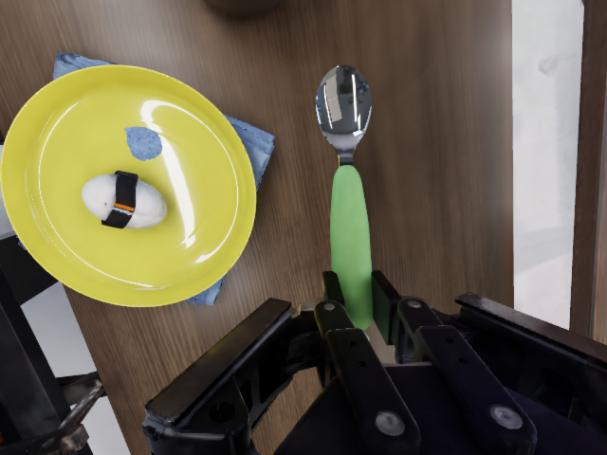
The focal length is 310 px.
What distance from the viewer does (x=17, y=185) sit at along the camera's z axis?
23.5 cm

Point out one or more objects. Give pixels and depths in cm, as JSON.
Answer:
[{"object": "yellow plate", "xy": [58, 231], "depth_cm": 25.4}, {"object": "spoon", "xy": [346, 85], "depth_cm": 17.4}]

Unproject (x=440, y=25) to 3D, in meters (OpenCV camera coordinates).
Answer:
(0.120, -0.178, 0.274)

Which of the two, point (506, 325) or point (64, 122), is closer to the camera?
point (506, 325)

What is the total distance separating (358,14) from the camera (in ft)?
0.870

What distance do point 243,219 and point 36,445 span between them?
0.251m

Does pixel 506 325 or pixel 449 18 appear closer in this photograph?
pixel 506 325

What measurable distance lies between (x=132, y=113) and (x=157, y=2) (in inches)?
3.64

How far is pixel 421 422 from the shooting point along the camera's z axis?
73mm

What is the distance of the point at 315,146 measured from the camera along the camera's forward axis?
28.7 cm

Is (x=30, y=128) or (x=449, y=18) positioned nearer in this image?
(x=30, y=128)

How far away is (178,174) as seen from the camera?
25.2 cm

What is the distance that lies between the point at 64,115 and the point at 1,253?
0.230 m

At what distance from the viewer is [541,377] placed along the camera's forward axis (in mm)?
101

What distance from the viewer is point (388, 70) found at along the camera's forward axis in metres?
0.278

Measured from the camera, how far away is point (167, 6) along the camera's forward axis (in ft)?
0.816

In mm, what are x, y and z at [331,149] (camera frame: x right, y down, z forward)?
(26, -72, 289)

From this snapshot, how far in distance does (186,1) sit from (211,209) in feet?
0.546
